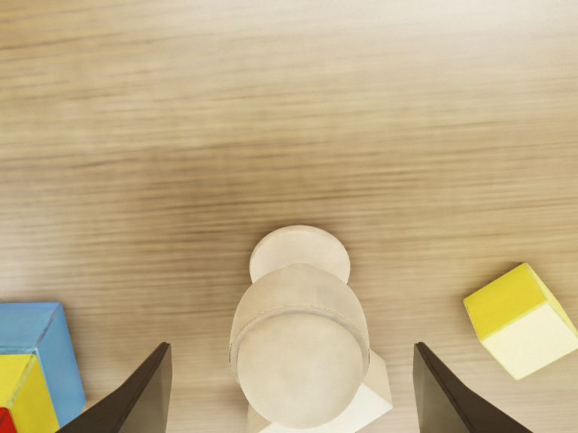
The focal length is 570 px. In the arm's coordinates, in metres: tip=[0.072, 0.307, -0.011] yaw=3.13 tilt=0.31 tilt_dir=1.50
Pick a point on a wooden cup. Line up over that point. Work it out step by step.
Wooden cup: at (322, 289)
Where the gripper would land: (293, 301)
Gap right in the picture: about 0.010 m
Gap up in the picture: about 0.009 m
Picture right, in the arm's axes = (cos(yaw), sin(yaw)) = (cos(3.13), sin(3.13)) = (-1.000, 0.012)
Picture up, in the arm's axes = (-sin(yaw), cos(yaw)) = (-0.012, -1.000)
Move = gap right * picture right + gap up * picture up = 0.010 * (-1.000, 0.012) + 0.009 * (-0.012, -1.000) = (-0.010, -0.009) m
New position = tip + move = (0.072, 0.307) + (-0.010, -0.009) = (0.062, 0.298) m
Distance to move = sqrt((-0.010)^2 + (-0.009)^2) = 0.013 m
Already lined up (within 0.02 m)? 0.013 < 0.02, so yes
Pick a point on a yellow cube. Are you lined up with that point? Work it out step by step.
Yellow cube: at (518, 341)
Where the gripper would land: (293, 301)
Gap right in the picture: about 0.088 m
Gap up in the picture: about -0.029 m
Picture right, in the arm's axes = (cos(yaw), sin(yaw)) = (cos(3.13), sin(3.13)) = (-1.000, 0.012)
Picture up, in the arm's axes = (-sin(yaw), cos(yaw)) = (-0.012, -1.000)
Move = gap right * picture right + gap up * picture up = 0.088 * (-1.000, 0.012) + (-0.029) * (-0.012, -1.000) = (-0.088, 0.030) m
New position = tip + move = (0.072, 0.307) + (-0.088, 0.030) = (-0.016, 0.337) m
Distance to move = sqrt((-0.088)^2 + 0.030^2) = 0.093 m
Lined up (within 0.02 m)? 0.093 >= 0.02, so no
